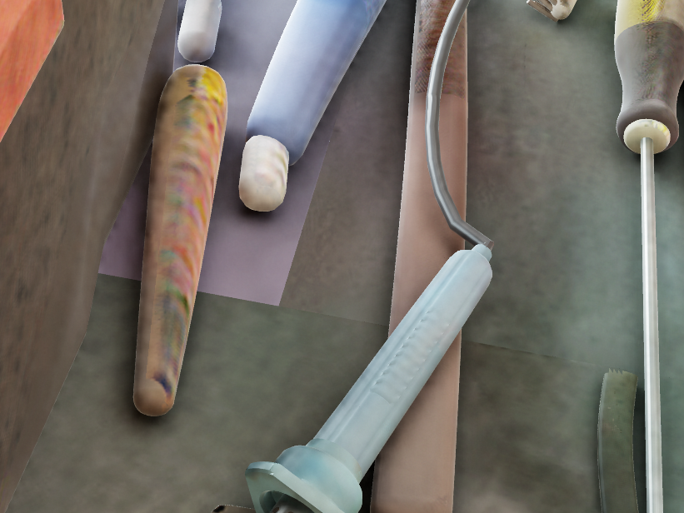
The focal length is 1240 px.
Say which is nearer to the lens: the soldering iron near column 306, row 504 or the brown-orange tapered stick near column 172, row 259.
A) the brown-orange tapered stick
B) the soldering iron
B

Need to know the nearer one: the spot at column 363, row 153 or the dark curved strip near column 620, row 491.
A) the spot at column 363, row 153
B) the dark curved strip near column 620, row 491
B

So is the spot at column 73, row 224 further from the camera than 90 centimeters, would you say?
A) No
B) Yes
A

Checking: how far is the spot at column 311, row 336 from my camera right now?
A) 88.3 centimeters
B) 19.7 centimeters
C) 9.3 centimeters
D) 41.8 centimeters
D

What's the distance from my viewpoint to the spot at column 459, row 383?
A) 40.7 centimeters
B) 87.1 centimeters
A

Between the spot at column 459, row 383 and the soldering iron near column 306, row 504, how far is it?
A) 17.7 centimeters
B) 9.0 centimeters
B

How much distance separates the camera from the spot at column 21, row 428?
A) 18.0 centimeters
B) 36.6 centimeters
B

